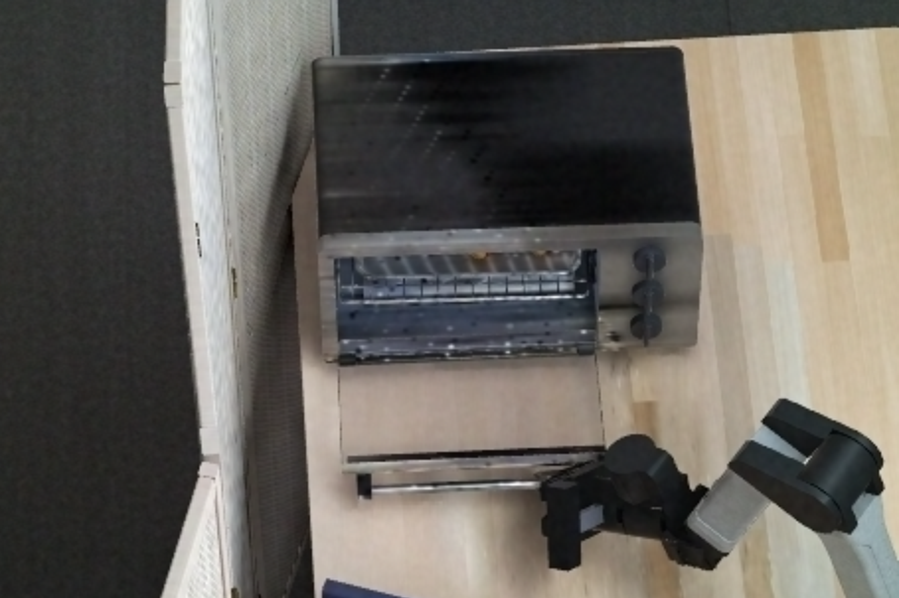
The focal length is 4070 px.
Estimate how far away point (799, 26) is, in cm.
581.0
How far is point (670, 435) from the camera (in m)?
4.506
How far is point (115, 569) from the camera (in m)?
5.323
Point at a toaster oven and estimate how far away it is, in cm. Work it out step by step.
Position in the image: (489, 135)
Edge pixels: (318, 279), (701, 264)
Apparent size = sqrt((701 - 318)^2 + (279 - 264)^2) = 383 px
True size ≈ 41.8 cm
Distance = focal length * true size / apparent size = 4070 * 41.8 / 383 = 444.2 cm
